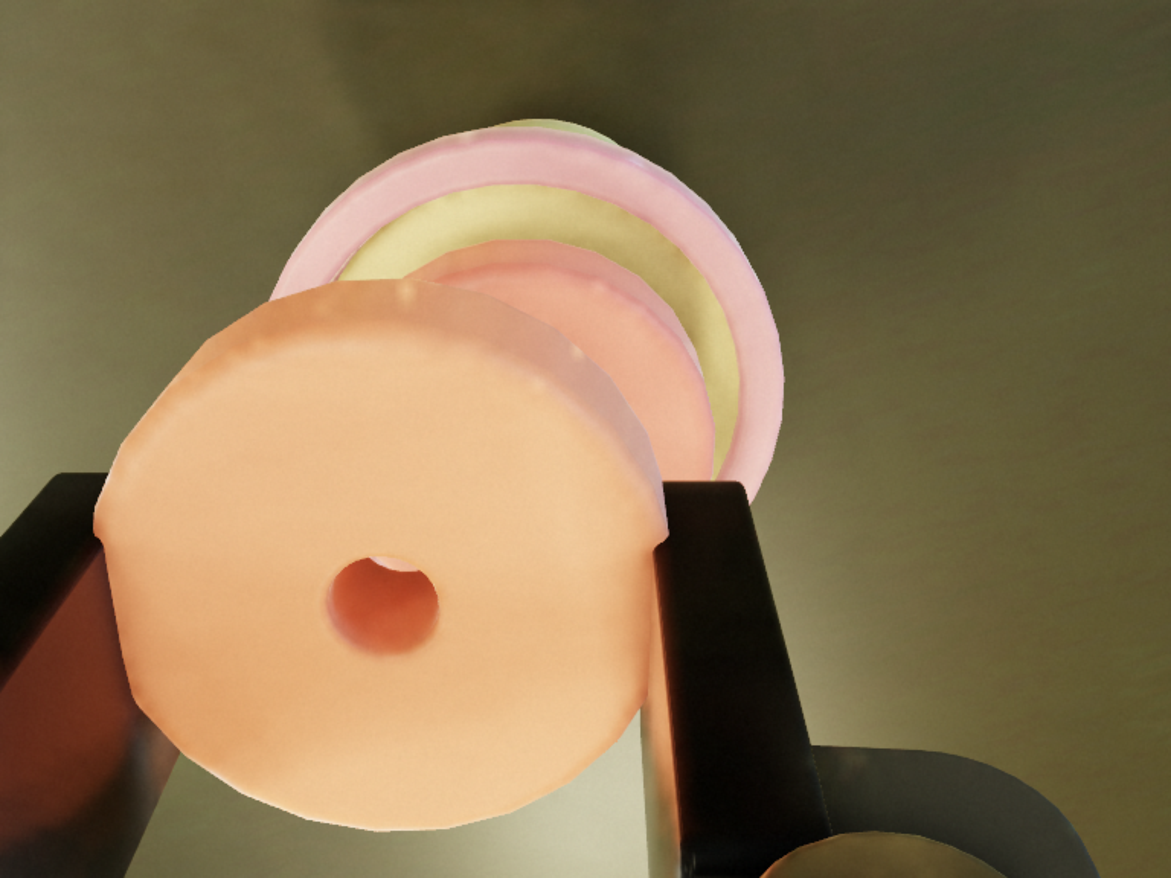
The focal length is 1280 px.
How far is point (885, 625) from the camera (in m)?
0.207
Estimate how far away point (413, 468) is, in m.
0.076
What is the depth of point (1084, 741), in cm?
21.8
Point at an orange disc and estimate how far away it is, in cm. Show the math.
Location: (308, 485)
Edge pixels: (116, 618), (663, 492)
Apparent size = √((663 − 116)² + (618 − 492)²) = 561 px
Actual size ≈ 3.5 cm
Depth = focal length × actual size ÷ apparent size = 1280 × 3.5 ÷ 561 = 8.0 cm
